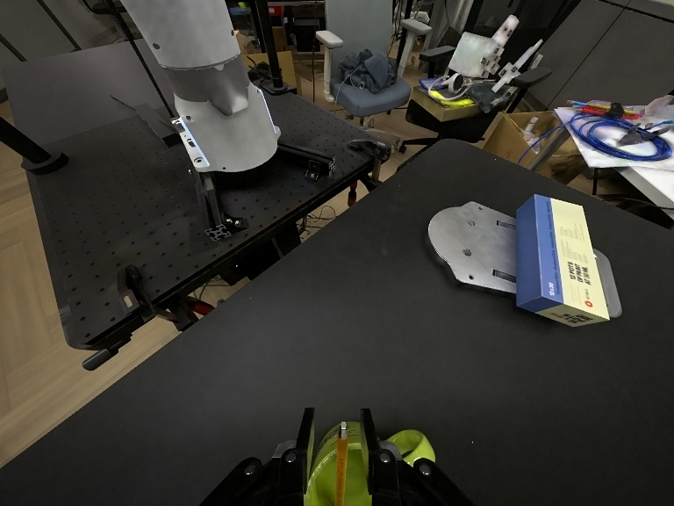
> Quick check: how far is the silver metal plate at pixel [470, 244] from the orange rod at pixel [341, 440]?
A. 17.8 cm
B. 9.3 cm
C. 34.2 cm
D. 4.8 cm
C.
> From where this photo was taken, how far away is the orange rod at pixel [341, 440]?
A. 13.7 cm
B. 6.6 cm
A.
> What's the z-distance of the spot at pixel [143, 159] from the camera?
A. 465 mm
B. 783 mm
A.
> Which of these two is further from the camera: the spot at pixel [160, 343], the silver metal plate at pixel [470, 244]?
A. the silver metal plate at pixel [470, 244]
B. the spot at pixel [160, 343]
B.
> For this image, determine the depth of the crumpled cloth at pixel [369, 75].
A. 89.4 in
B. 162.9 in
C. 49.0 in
C.
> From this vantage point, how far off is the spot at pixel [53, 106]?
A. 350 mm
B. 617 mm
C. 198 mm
B.
